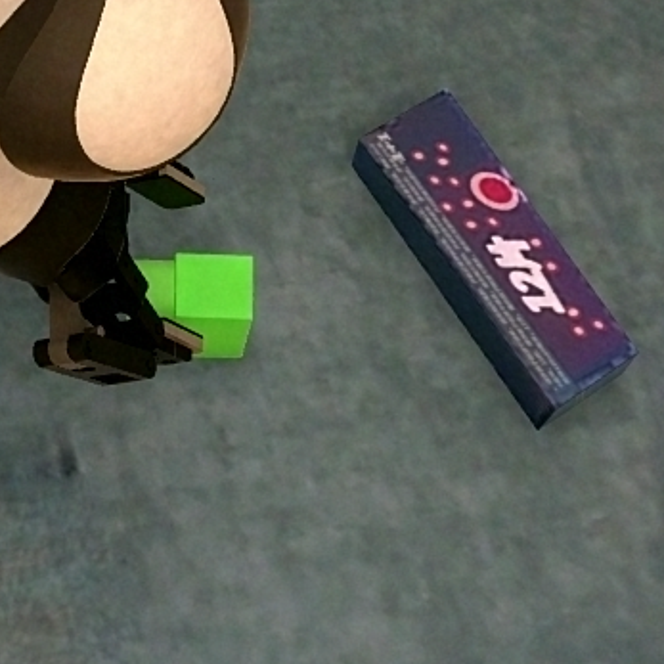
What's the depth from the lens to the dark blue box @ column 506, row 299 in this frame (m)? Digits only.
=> 1.25
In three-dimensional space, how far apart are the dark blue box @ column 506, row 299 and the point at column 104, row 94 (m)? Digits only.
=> 0.42
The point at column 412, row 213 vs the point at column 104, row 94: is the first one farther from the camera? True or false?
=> true
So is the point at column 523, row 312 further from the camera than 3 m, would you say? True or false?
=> false
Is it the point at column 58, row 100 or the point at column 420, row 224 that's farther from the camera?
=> point at column 420, row 224
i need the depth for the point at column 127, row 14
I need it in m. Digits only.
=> 0.86
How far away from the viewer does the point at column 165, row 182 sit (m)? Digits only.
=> 1.18
